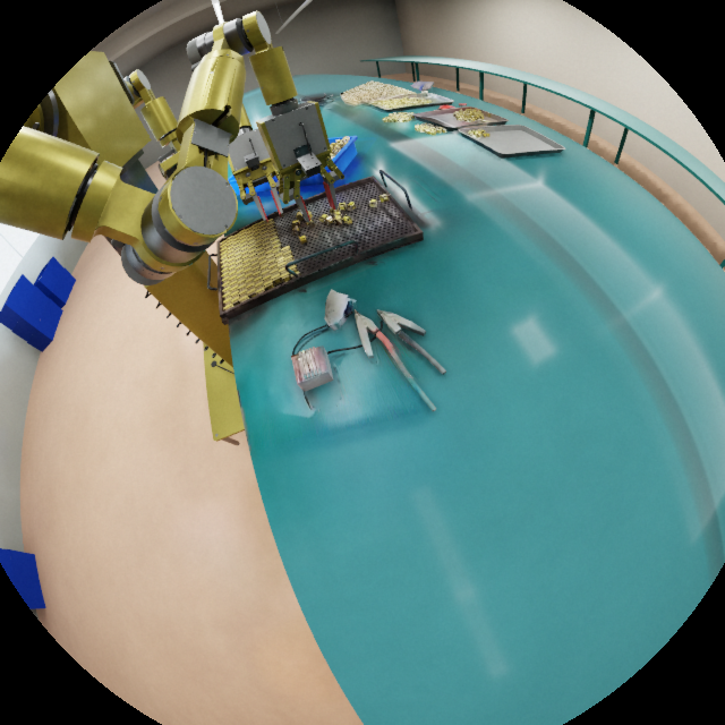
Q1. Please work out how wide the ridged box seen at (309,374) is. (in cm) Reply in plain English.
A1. The ridged box seen at (309,374) measures 5 centimetres across.

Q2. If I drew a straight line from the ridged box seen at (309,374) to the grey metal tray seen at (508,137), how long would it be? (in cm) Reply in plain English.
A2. The segment joining the ridged box seen at (309,374) and the grey metal tray seen at (508,137) has a length of 108 centimetres.

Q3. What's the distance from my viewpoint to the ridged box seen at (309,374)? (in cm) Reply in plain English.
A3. Judging by eye, the ridged box seen at (309,374) is 37 centimetres from the camera.

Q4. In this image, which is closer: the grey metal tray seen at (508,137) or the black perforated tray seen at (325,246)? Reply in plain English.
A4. In the comparison between the grey metal tray seen at (508,137) and the black perforated tray seen at (325,246), the closer to the camera is the black perforated tray.

